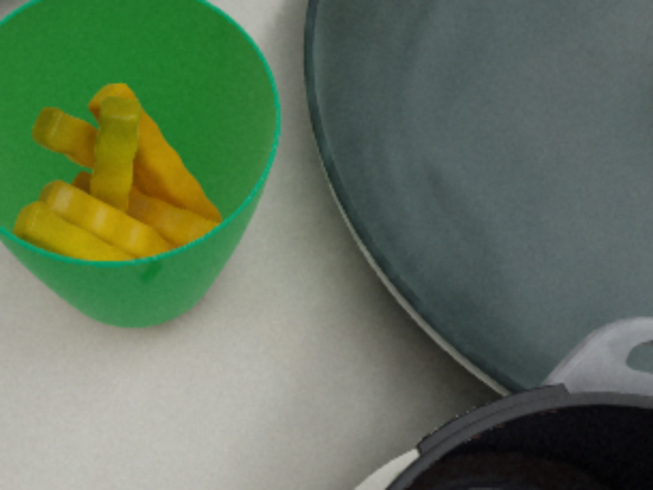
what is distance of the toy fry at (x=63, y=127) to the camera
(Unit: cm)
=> 25.8 centimetres
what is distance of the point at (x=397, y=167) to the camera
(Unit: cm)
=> 30.9 centimetres
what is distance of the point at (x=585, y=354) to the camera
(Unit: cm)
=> 19.9 centimetres
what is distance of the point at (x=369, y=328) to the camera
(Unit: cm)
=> 29.4 centimetres
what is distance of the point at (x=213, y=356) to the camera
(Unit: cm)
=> 28.5 centimetres
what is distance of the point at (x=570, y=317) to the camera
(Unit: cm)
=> 29.5 centimetres
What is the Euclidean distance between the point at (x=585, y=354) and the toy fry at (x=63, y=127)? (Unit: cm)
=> 14.5 centimetres
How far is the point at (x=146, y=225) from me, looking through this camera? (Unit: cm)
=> 27.1 centimetres
